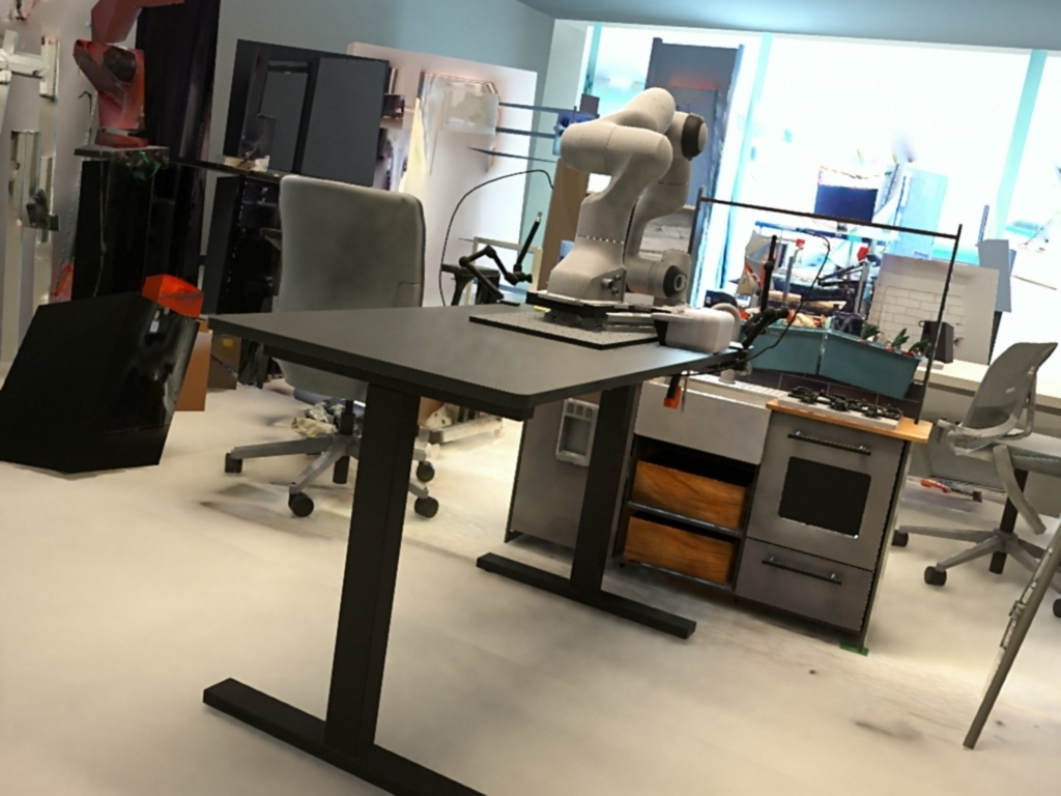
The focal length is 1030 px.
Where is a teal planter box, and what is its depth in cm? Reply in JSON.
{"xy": [838, 352], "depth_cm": 280.5}
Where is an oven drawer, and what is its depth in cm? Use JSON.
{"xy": [778, 584], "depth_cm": 271.6}
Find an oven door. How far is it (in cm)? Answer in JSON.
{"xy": [816, 481], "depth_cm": 265.1}
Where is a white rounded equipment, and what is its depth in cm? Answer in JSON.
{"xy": [710, 339], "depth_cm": 218.2}
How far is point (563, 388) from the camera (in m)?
1.539
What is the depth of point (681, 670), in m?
2.371
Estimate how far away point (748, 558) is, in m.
2.742
